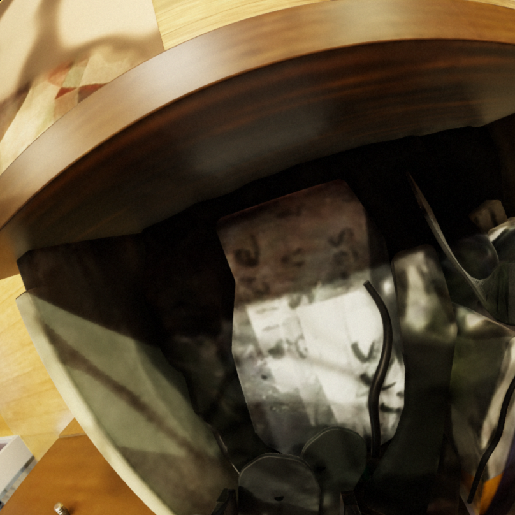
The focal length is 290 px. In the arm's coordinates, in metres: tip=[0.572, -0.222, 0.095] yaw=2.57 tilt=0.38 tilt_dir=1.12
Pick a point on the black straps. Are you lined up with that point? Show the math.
Black straps: at (405, 498)
Going straight down, the gripper lands at: (287, 497)
Error right in the image ~ 0.073 m
Error up in the image ~ -0.011 m
Image right, in the arm's axes = (cos(yaw), sin(yaw)) = (cos(2.57), sin(2.57)) = (-0.841, 0.541)
Image up, in the arm's axes = (-sin(yaw), cos(yaw)) = (-0.541, -0.841)
Move = error right * image right + error up * image up = 0.073 * (-0.841, 0.541) + (-0.011) * (-0.541, -0.841) = (-0.055, 0.049) m
Goal = tip + move = (0.572, -0.222) + (-0.055, 0.049) = (0.517, -0.173) m
Length of the move = sqrt((-0.055)**2 + 0.049**2) = 0.074 m
Lined up (within 0.02 m)? 0.074 >= 0.02, so no
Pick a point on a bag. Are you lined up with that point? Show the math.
Bag: at (300, 325)
Going straight down, the gripper lands at: (287, 497)
Error right in the image ~ 0.009 m
Error up in the image ~ 0.091 m
Image right, in the arm's axes = (cos(yaw), sin(yaw)) = (cos(2.57), sin(2.57)) = (-0.841, 0.541)
Image up, in the arm's axes = (-sin(yaw), cos(yaw)) = (-0.541, -0.841)
Move = error right * image right + error up * image up = 0.009 * (-0.841, 0.541) + 0.091 * (-0.541, -0.841) = (-0.057, -0.072) m
Goal = tip + move = (0.572, -0.222) + (-0.057, -0.072) = (0.515, -0.294) m
Length of the move = sqrt((-0.057)**2 + (-0.072)**2) = 0.092 m
Lined up (within 0.02 m)? 0.092 >= 0.02, so no
